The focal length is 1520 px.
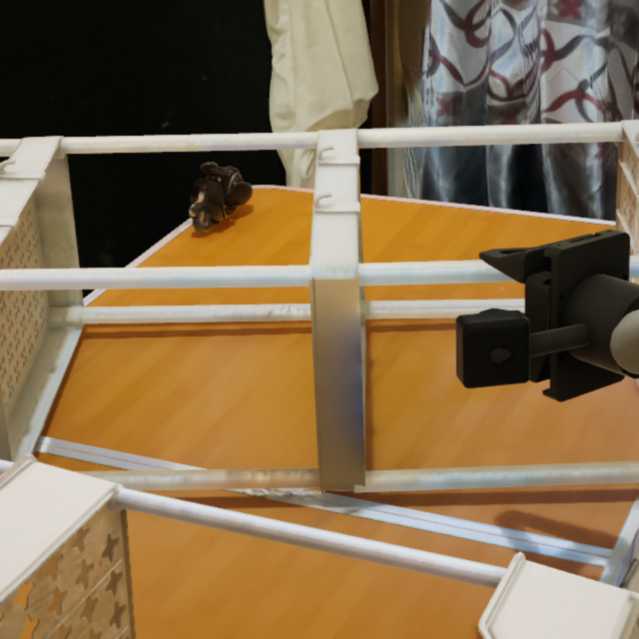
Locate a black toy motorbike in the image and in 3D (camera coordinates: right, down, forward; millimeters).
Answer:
(204, 193), at (-125, -136, 1641)

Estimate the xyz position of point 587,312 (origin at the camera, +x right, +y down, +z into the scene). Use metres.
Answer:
(0.166, -0.005, 0.941)

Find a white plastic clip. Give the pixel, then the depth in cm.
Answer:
(326,161), 125.4 cm

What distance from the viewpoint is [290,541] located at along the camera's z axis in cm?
77.4

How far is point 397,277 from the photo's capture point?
3.501ft

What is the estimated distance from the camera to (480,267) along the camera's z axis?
106.4 cm

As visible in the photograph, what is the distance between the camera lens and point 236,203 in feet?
5.491

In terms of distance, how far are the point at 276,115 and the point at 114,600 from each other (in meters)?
1.815

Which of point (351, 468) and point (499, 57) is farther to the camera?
point (499, 57)

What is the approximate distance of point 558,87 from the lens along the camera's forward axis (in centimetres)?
250.7

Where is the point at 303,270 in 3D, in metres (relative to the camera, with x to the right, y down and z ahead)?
(-0.012, -0.035, 1.069)

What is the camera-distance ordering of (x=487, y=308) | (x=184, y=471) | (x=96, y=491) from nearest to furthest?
(x=96, y=491), (x=184, y=471), (x=487, y=308)

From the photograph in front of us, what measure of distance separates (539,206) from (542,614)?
2.012 meters

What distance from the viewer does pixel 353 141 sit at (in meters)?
1.308

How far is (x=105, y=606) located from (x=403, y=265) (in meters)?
0.356

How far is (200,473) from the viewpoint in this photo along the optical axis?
114.6cm

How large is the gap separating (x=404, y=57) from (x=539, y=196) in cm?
39.2

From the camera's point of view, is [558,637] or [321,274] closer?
[558,637]

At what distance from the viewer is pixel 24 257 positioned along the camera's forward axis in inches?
52.72
